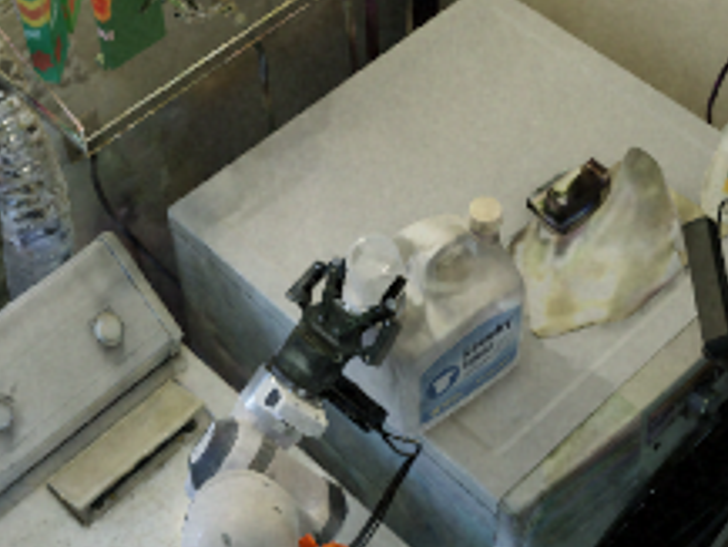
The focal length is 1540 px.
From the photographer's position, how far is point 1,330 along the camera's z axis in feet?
6.597

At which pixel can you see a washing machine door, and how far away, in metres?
[692, 478], 2.186 metres

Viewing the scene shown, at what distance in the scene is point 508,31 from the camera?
2413 millimetres

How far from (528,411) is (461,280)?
231 mm

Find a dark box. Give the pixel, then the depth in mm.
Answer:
[575,199], 2139 mm

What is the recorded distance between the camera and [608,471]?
203.2cm

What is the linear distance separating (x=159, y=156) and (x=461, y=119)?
560mm

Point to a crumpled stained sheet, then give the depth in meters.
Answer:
(622,233), 2.112 meters

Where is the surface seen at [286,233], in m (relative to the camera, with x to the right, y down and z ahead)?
(-0.109, -0.057, 2.184)

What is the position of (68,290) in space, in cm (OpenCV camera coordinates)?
(-39.2, 2.2, 205.4)

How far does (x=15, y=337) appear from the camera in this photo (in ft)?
6.620

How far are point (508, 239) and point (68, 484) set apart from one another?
0.680 m

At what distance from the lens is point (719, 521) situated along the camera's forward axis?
251.4 centimetres

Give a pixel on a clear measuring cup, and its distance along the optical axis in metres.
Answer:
(384, 263), 1.763 metres

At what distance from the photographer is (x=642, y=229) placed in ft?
6.934

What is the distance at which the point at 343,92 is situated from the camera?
7.679 ft

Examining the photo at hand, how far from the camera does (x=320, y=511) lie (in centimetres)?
167.2
